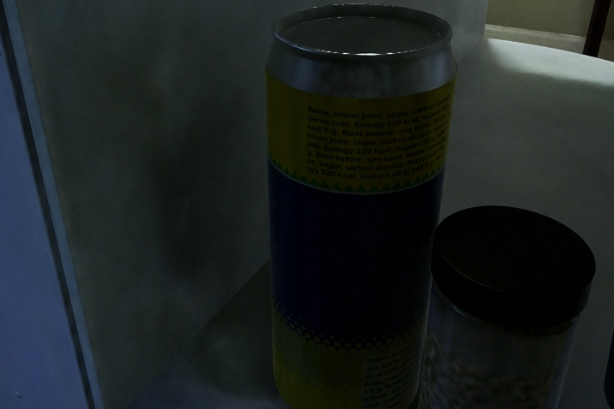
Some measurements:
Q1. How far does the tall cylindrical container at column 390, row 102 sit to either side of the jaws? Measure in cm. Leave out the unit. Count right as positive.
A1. 2.7

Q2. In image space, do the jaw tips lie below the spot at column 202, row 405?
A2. no

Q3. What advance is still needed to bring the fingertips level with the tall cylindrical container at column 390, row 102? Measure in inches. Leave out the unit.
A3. 3.2

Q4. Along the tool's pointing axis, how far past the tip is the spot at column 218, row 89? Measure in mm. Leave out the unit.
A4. 165

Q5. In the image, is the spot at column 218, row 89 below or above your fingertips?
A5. above

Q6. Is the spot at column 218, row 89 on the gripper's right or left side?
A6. left

